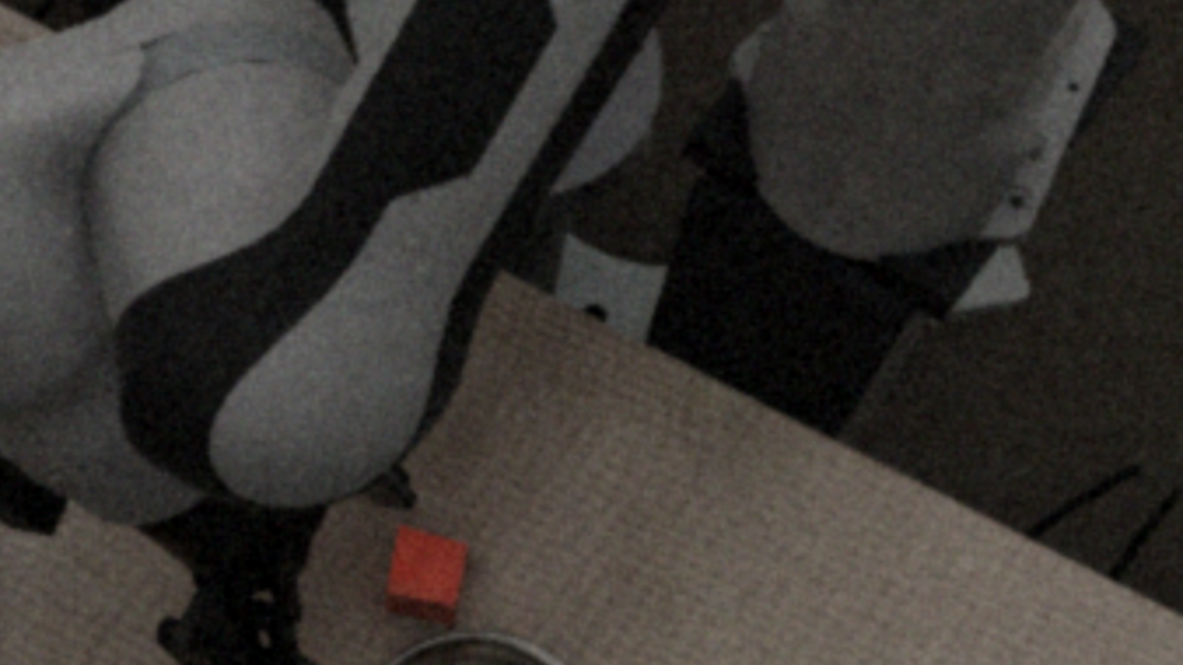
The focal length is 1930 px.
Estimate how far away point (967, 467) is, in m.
1.782
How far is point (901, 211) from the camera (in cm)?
100.6
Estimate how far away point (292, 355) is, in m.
0.526
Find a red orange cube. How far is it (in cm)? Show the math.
Pixel: (435, 596)
Opposite edges: (417, 619), (437, 536)
Apparent size = sqrt((437 - 417)**2 + (619 - 536)**2) = 85 px
Physical size ~ 4.5 cm
Distance from the camera = focal length * physical size / apparent size = 1930 * 4.5 / 85 = 102.2 cm
